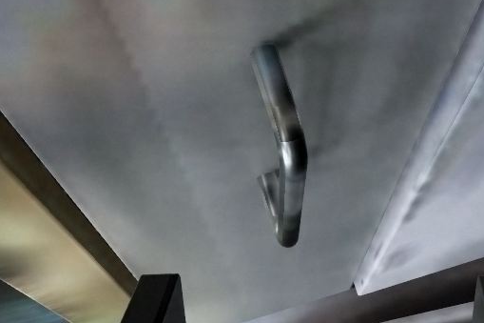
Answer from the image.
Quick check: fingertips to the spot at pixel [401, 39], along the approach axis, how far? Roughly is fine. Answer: Approx. 12 centimeters
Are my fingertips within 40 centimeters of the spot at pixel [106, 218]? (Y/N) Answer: Y
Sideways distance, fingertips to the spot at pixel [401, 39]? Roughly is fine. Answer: 2 centimeters right
